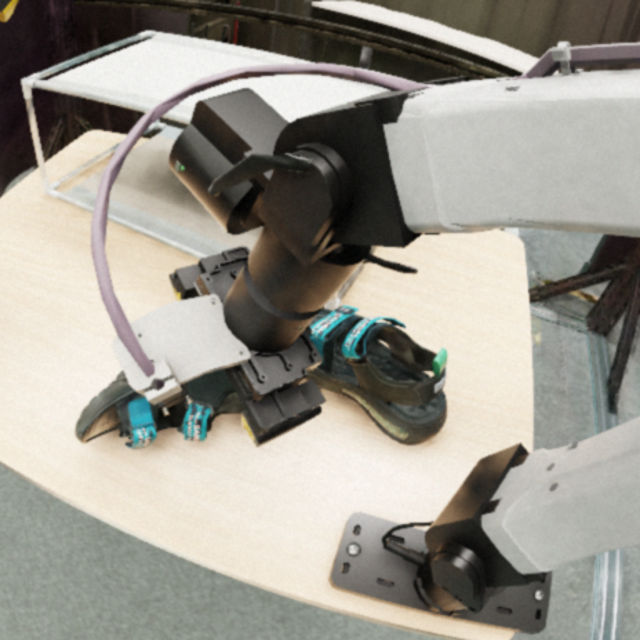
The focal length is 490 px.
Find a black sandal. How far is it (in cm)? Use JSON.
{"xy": [378, 384], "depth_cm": 42.7}
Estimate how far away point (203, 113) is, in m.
0.25
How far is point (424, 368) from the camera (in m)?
0.45
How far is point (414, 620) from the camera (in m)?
0.33
